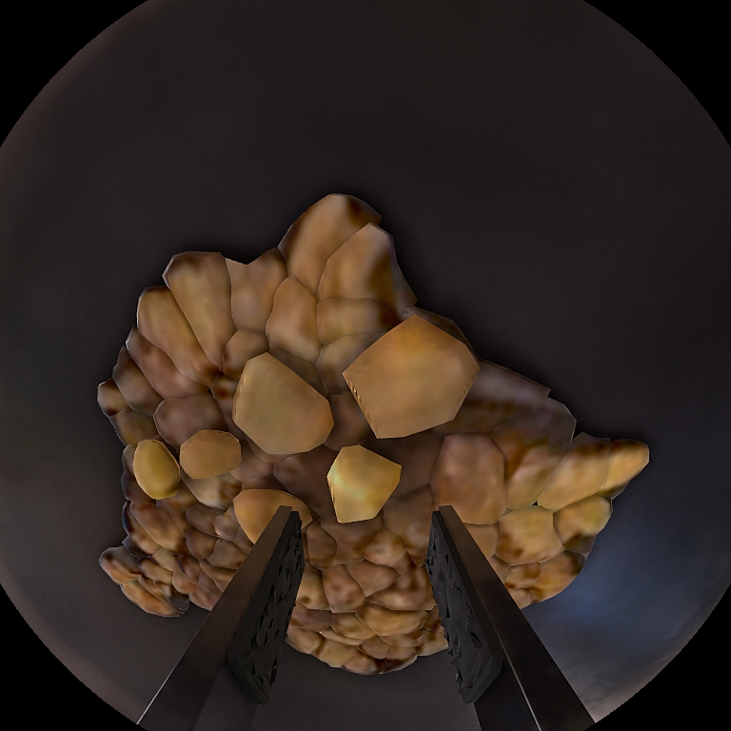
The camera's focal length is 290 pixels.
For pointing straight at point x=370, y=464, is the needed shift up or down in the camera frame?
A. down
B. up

B. up

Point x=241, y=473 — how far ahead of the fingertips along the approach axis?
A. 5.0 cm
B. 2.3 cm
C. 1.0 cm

A. 5.0 cm

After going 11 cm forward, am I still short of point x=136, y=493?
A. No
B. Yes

A. No

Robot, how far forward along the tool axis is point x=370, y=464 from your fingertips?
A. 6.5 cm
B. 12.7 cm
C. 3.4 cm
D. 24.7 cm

C. 3.4 cm

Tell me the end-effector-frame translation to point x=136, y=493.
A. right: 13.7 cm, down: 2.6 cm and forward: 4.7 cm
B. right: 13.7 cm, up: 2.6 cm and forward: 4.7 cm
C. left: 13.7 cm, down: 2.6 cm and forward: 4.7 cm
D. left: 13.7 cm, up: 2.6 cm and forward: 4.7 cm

C. left: 13.7 cm, down: 2.6 cm and forward: 4.7 cm

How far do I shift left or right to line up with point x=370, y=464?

right: 0.2 cm

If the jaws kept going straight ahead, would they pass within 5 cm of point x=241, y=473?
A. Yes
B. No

B. No

